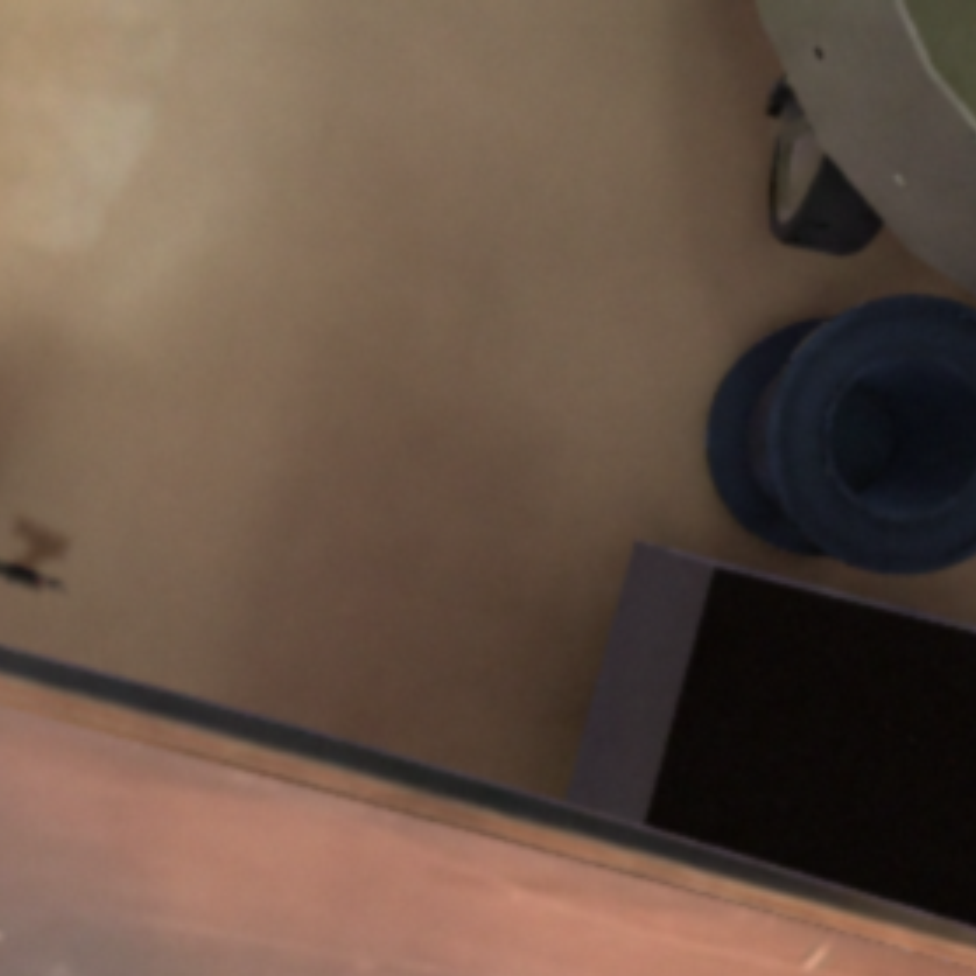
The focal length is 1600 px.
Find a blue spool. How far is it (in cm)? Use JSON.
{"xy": [876, 488], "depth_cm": 100.1}
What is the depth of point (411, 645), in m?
1.050
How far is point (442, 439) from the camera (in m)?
1.034
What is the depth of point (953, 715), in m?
0.805
